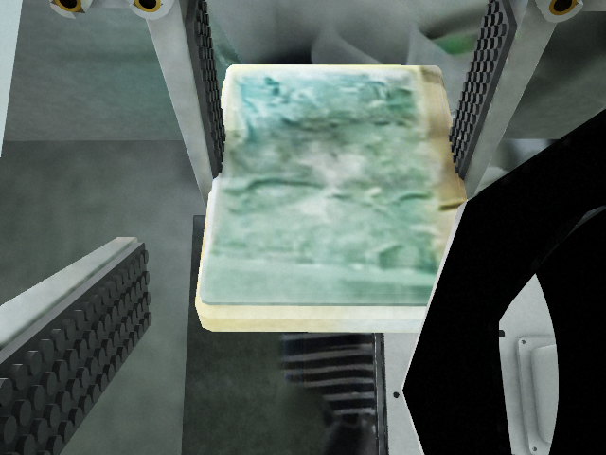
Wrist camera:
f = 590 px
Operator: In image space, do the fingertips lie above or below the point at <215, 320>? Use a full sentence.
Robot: In the picture, the fingertips are above the point at <215, 320>.
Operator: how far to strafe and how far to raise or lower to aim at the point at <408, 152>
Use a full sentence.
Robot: Along its own axes, the gripper should go toward the point at <408, 152> by 2.4cm right and 2.5cm up.
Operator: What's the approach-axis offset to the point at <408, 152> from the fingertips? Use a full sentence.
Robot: To be level with the point at <408, 152>, the gripper must still advance 5.6cm.
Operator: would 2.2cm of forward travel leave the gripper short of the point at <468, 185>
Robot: Yes
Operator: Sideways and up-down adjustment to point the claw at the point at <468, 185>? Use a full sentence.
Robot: Depth aside, aligning with the point at <468, 185> needs a move of 4.4cm right and 1.4cm up.
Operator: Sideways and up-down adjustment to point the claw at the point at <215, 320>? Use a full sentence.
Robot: To line the gripper up with the point at <215, 320>, it should move 3.8cm left and 2.3cm down.
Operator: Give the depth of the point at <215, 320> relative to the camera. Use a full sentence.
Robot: Looking through the camera, the point at <215, 320> is about 17.4cm away.
